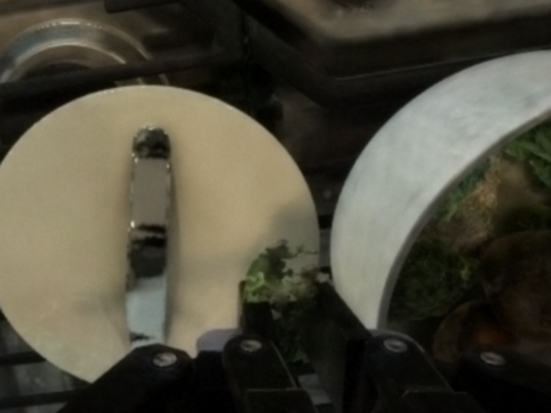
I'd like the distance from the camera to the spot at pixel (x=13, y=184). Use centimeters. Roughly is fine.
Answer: About 30 centimeters.
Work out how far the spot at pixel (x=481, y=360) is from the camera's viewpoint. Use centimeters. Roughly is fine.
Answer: About 13 centimeters.
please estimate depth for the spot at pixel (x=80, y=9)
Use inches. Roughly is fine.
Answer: About 13 inches.
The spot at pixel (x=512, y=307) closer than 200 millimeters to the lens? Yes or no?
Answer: No.
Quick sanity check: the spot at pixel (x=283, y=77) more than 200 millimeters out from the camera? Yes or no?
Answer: Yes.
